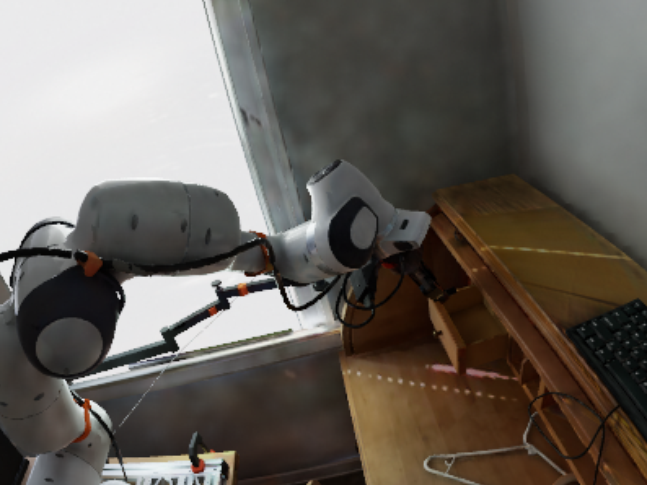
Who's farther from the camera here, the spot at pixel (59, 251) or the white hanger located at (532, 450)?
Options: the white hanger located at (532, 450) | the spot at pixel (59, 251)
the white hanger located at (532, 450)

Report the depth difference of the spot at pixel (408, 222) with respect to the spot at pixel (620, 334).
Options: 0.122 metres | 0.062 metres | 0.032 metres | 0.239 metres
0.239 metres

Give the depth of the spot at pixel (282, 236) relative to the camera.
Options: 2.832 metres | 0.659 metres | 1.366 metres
0.659 metres

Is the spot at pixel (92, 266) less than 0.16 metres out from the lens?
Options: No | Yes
No

